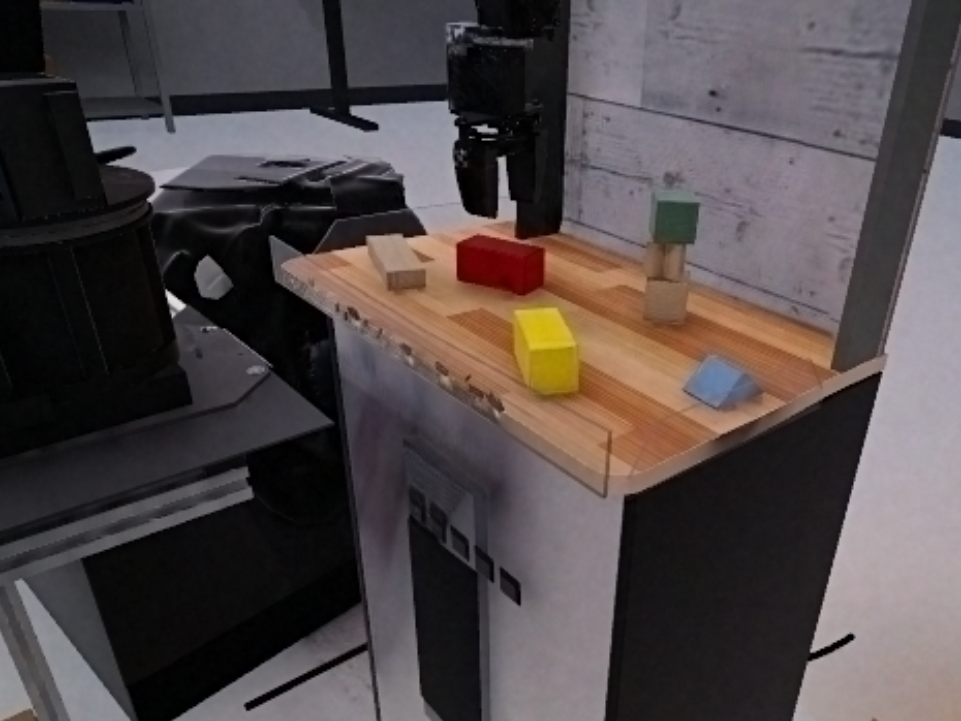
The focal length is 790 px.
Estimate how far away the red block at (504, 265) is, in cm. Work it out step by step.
Physical size ≈ 6.7 cm
Edge pixels: (457, 255), (545, 274)
Apparent size = √((545 - 457)² + (274 - 255)²) = 90 px
Depth = focal length · physical size / apparent size = 790 · 6.7 / 90 = 58.8 cm
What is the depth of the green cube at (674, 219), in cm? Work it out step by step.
Physical size ≈ 3.6 cm
Edge pixels: (674, 190), (674, 243)
Apparent size = 243 - 190 = 53 px
Depth = focal length · physical size / apparent size = 790 · 3.6 / 53 = 53.7 cm
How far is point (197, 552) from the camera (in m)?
0.831
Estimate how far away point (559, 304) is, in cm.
57.2
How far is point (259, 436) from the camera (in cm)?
36.2
